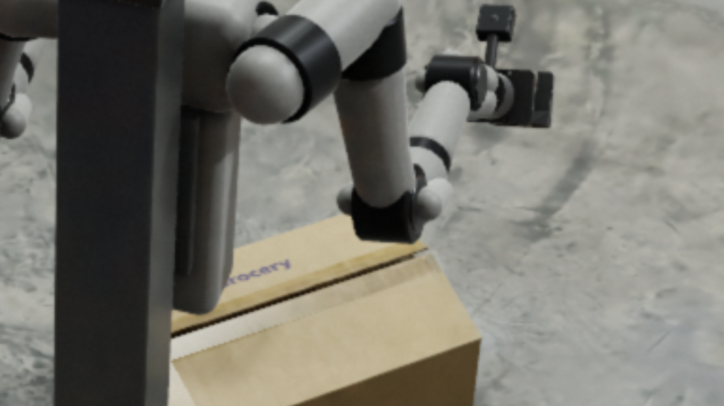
Q1. Measure the straight-line distance from the surface at (615, 138) to the surface at (452, 113). (Unit: metres)
A1. 1.21 m

Q2. Measure the straight-line distance from the surface at (629, 367) to the surface at (177, 59). (Unit: metres)
A2. 1.45 m

Q3. Measure the straight-line distance from the surface at (503, 175) to the surface at (416, 23). (Unit: metres)
A3. 0.36 m

